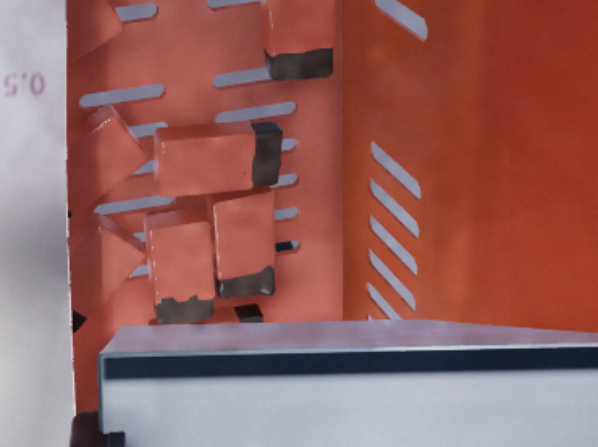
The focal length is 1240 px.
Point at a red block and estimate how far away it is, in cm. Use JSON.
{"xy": [248, 236], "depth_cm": 43.9}
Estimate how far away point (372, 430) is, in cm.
15.0
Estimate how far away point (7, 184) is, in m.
0.37
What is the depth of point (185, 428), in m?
0.15
